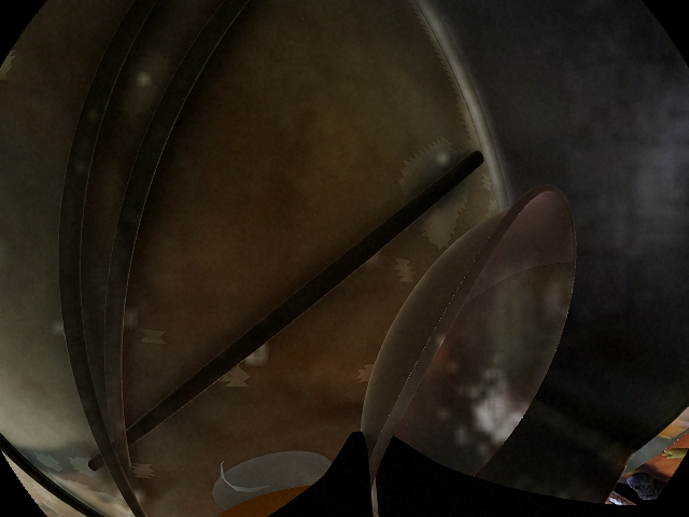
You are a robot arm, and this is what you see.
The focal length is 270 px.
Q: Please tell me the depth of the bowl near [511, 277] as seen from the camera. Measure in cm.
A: 12.5 centimetres
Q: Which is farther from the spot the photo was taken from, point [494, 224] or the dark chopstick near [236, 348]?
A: the dark chopstick near [236, 348]
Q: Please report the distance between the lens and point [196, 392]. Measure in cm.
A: 7.6 centimetres
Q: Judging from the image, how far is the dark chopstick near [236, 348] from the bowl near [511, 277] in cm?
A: 13.3 centimetres
